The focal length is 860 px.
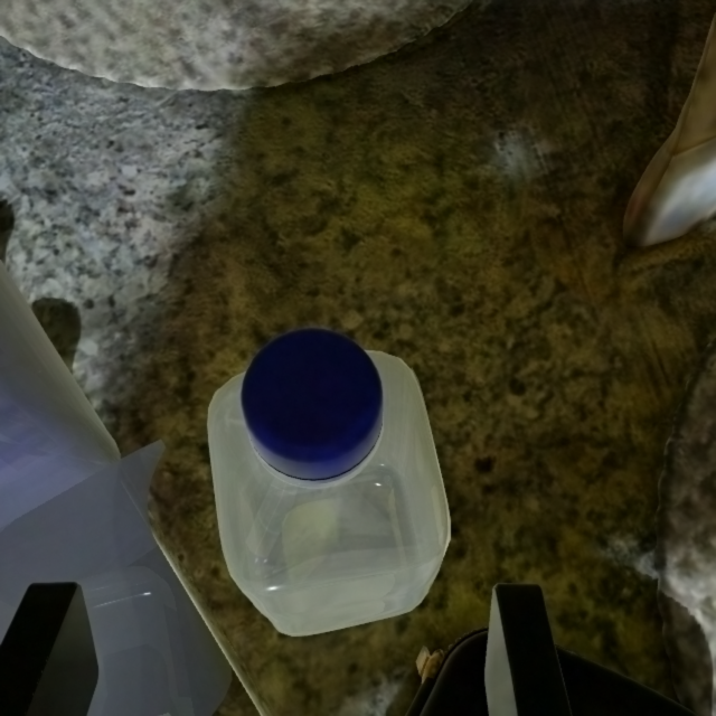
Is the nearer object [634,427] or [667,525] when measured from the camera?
[667,525]

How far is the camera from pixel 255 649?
0.331 meters

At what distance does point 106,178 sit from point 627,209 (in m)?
0.251

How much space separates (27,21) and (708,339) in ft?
1.235

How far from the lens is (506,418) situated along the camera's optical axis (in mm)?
367

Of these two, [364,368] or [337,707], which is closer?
[364,368]

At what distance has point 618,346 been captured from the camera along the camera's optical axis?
0.381 meters

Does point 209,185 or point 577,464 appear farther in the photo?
point 209,185

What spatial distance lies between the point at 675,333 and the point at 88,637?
1.034ft

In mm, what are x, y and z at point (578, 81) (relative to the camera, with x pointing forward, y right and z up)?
(440, 114, 142)

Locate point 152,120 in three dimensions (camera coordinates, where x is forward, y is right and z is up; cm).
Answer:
(43.0, -10.3, 11.9)

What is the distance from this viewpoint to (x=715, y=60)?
1.005 ft

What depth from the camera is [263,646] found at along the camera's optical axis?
331 millimetres

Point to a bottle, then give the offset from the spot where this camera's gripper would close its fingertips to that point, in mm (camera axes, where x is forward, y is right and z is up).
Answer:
[311, 530], offset (64, 0, -1)

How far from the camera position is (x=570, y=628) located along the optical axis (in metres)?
0.333

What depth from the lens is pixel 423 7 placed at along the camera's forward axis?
1.486 ft

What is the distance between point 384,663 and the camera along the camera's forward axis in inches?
12.90

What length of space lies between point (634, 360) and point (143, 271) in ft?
0.741
